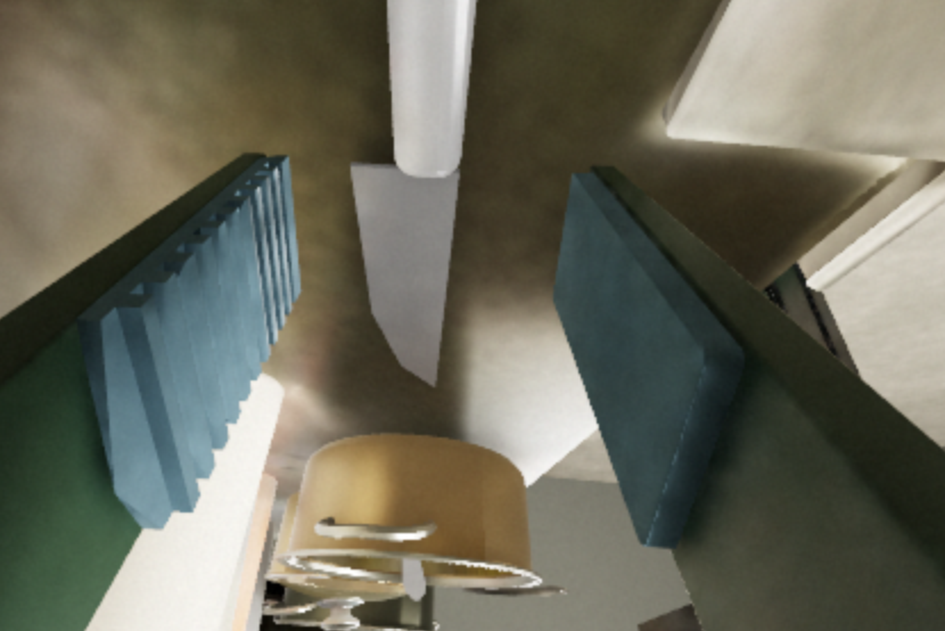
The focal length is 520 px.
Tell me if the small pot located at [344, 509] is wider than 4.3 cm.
yes
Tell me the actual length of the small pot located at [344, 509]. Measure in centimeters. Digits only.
17.6
